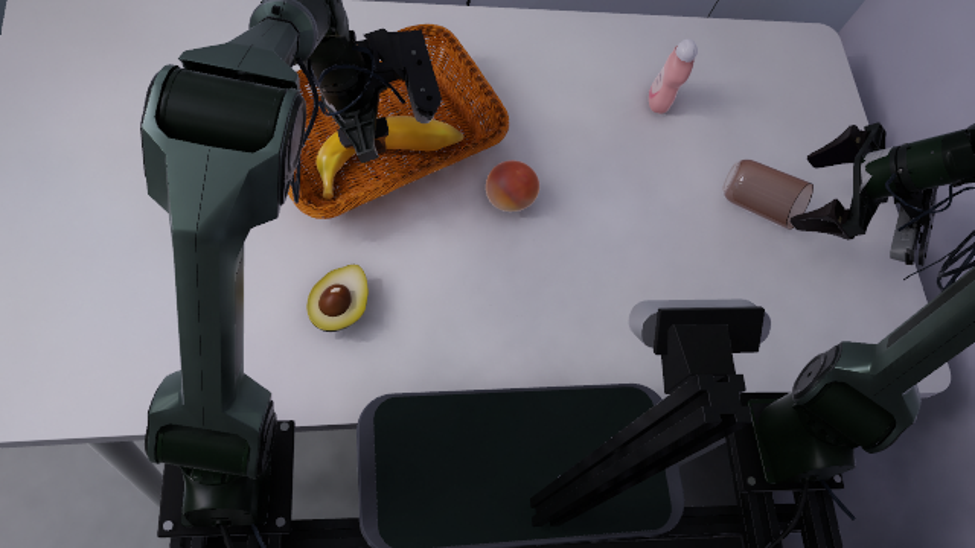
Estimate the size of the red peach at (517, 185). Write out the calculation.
True span ≈ 6.5 cm
Edge pixels: (486, 185), (538, 185)
Apparent span = 538 − 486 = 52 px
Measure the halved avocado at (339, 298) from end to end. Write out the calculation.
True span ≈ 7.3 cm
Edge pixels: (306, 310), (368, 289)
Apparent span = √((368 − 306)² + (310 − 289)²) = 65 px
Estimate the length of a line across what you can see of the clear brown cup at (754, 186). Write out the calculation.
True span ≈ 11.3 cm
Edge pixels: (726, 175), (805, 208)
Apparent span = √((805 − 726)² + (208 − 175)²) = 86 px
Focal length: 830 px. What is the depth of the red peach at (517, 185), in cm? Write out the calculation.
Depth = focal length × true span / apparent span = 830 × 6.5 / 52 = 103.8 cm
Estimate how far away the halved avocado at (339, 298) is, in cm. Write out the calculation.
Depth = focal length × true span / apparent span = 830 × 7.3 / 65 = 93.2 cm
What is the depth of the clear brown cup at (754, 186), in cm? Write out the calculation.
Depth = focal length × true span / apparent span = 830 × 11.3 / 86 = 109.1 cm
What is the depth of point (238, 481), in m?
0.735
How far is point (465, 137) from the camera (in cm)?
107.6
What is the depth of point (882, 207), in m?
1.177
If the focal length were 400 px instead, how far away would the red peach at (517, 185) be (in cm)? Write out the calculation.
Depth = focal length × true span / apparent span = 400 × 6.5 / 52 = 50.0 cm
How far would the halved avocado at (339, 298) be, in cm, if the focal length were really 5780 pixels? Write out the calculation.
Depth = focal length × true span / apparent span = 5780 × 7.3 / 65 = 649.1 cm
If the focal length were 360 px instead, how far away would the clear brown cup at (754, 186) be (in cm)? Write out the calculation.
Depth = focal length × true span / apparent span = 360 × 11.3 / 86 = 47.3 cm
